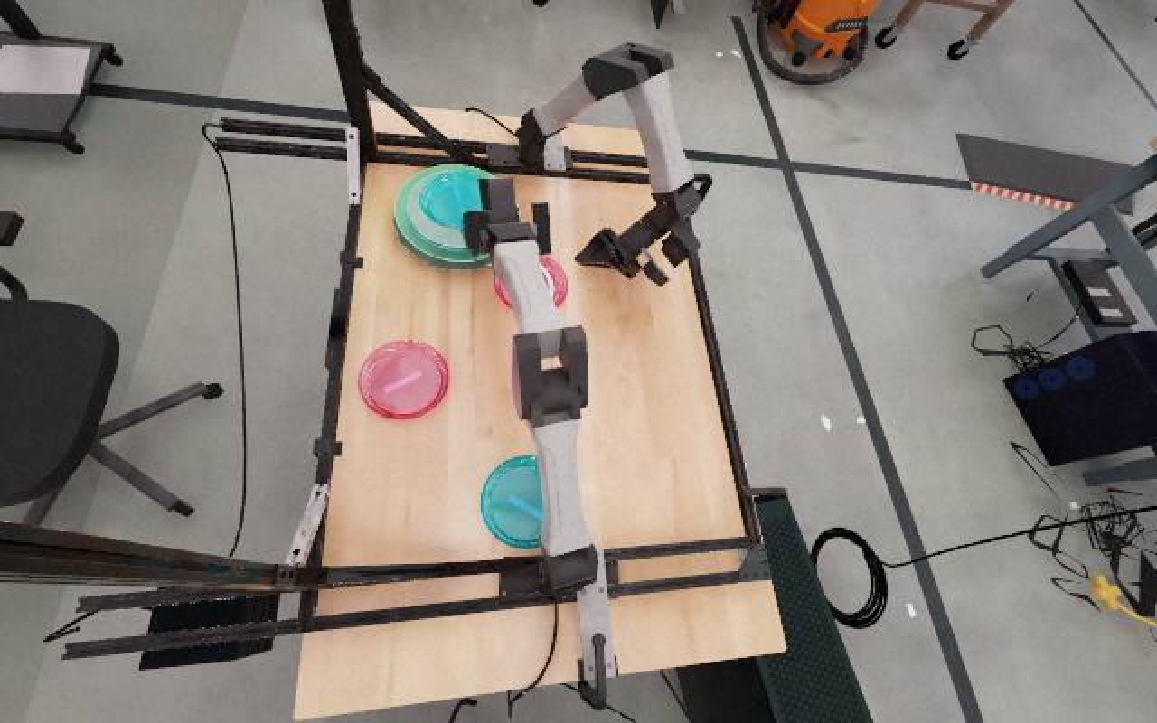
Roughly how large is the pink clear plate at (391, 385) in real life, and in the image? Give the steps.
Actual span ≈ 16.0 cm
Opposite edges: (357, 380), (450, 380)
Apparent span = 450 − 357 = 93 px
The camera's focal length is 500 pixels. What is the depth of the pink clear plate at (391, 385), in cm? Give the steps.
Depth = focal length × actual span ÷ apparent span = 500 × 16.0 ÷ 93 = 86.0 cm
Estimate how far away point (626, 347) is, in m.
1.041
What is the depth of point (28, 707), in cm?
124.0
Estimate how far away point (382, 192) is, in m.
1.084
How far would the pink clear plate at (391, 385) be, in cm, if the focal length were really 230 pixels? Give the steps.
Depth = focal length × actual span ÷ apparent span = 230 × 16.0 ÷ 93 = 39.6 cm
